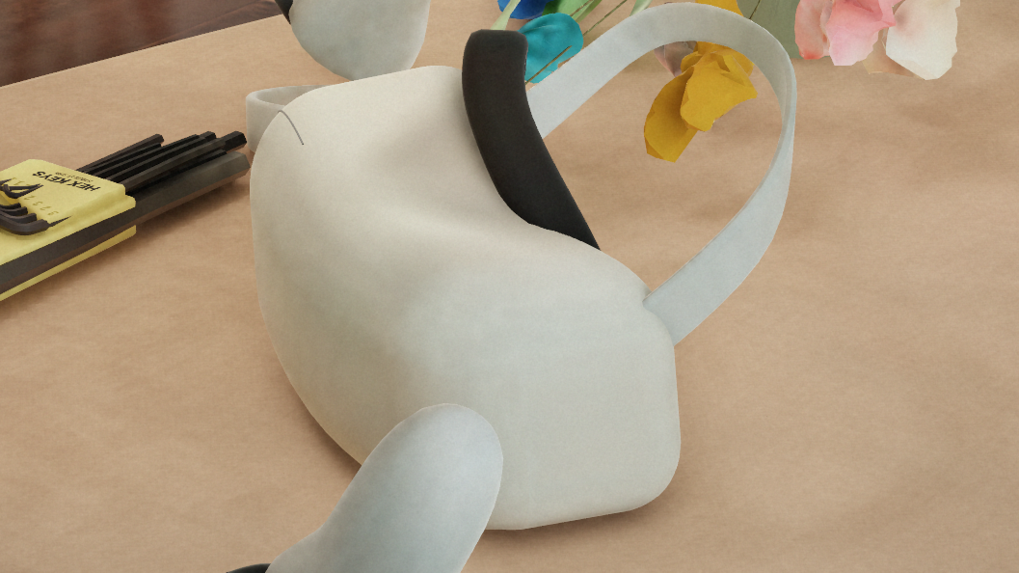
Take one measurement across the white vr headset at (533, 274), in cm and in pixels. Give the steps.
Real size ≈ 16.1 cm
Edge pixels: (262, 312), (771, 241)
Apparent size = √((771 − 262)² + (312 − 241)²) = 514 px
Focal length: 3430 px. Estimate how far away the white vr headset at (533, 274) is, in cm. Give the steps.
Depth = focal length × real size ÷ apparent size = 3430 × 16.1 ÷ 514 = 107.4 cm
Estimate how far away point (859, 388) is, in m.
1.11
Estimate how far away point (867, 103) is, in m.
1.33
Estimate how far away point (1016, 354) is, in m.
1.13
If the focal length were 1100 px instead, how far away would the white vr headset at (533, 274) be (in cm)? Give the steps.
Depth = focal length × real size ÷ apparent size = 1100 × 16.1 ÷ 514 = 34.5 cm
